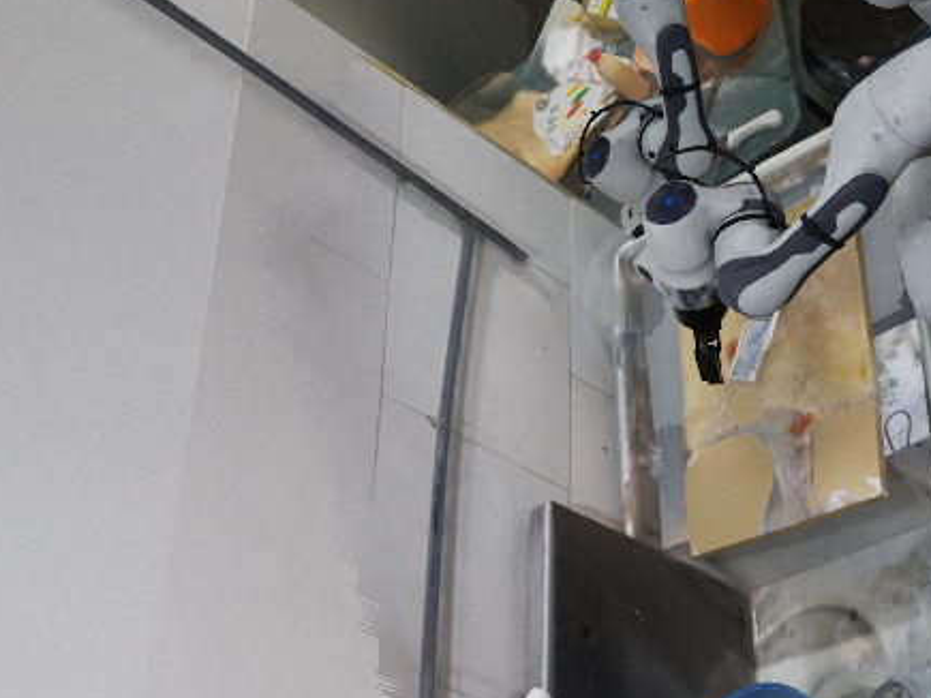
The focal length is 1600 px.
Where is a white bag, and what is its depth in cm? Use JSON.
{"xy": [557, 35], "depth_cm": 364.7}
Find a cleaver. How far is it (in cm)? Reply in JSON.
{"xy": [754, 356], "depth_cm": 275.3}
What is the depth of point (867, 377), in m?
2.58
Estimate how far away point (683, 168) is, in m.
2.49
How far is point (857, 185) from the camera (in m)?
1.88
